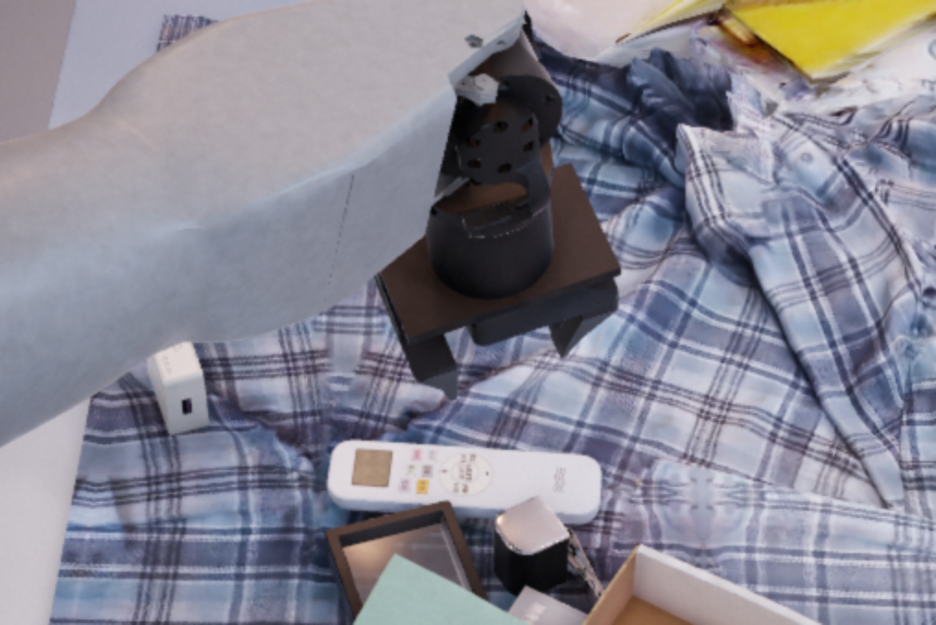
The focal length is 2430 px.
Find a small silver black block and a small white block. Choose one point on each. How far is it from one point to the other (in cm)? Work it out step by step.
Small silver black block: at (529, 526), depth ≈ 128.1 cm
Small white block: at (185, 377), depth ≈ 133.2 cm
Gap in the image plane ≈ 20.6 cm
Depth gap = 133.2 − 128.1 = 5.1 cm
Total distance = √(gap in the image plane² + depth gap²) = √(20.6² + 5.1²) = 21.2 cm
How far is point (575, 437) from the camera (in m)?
1.38
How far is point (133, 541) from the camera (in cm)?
131.4
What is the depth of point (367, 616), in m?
1.24
